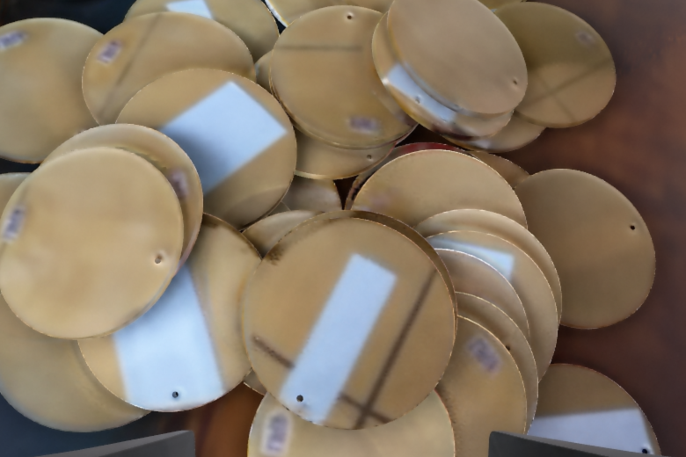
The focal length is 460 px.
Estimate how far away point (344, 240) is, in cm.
11.4
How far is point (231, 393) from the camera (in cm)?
12.4
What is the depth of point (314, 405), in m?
0.105
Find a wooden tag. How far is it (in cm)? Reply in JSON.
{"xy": [92, 226], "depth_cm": 11.5}
